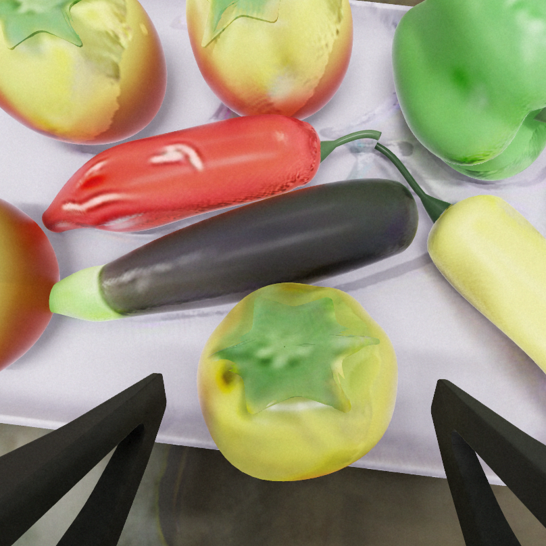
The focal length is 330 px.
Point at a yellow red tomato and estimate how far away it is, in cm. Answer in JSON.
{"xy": [271, 388], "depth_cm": 8.6}
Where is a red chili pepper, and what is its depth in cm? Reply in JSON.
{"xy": [174, 166], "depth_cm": 13.1}
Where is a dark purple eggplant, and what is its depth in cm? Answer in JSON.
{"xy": [319, 214], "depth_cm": 12.3}
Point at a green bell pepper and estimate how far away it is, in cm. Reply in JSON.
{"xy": [486, 103], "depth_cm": 11.7}
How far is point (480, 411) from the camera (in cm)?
8.4
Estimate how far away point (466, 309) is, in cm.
15.3
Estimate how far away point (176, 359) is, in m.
0.148
